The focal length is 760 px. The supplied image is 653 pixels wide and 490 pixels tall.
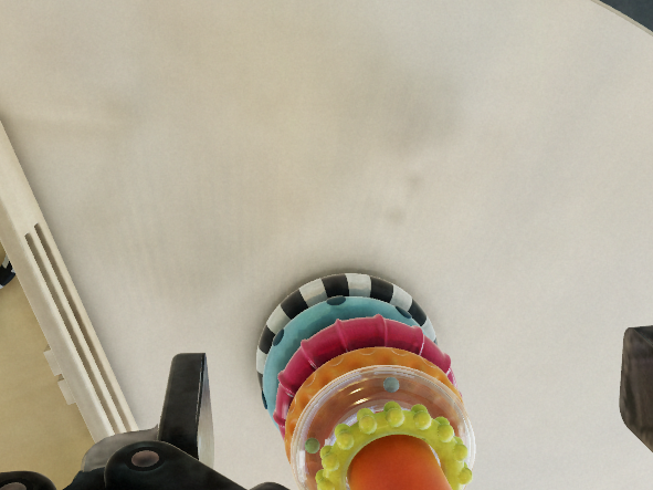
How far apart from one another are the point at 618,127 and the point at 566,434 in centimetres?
19.2

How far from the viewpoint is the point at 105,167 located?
410 millimetres

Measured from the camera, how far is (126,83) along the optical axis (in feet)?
1.311

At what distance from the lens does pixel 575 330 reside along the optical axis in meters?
0.477

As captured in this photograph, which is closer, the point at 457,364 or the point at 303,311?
the point at 303,311

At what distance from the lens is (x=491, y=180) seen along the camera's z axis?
44.4cm

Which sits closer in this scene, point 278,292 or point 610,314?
point 278,292

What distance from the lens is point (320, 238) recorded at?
0.439 m

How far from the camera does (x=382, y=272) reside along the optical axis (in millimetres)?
450

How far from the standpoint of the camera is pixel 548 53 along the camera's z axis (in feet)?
1.407

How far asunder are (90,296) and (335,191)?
0.154m

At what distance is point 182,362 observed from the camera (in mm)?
147

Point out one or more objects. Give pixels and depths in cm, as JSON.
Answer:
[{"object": "clear ring", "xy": [304, 460], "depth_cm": 33.5}]

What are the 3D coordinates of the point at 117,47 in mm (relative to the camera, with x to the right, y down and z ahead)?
(-112, -106, 394)

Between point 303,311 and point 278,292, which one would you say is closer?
point 303,311

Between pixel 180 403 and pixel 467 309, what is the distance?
1.151 ft

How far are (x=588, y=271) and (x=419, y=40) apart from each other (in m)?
0.172

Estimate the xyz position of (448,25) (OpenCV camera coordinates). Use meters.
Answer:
(0.065, -0.119, 0.417)
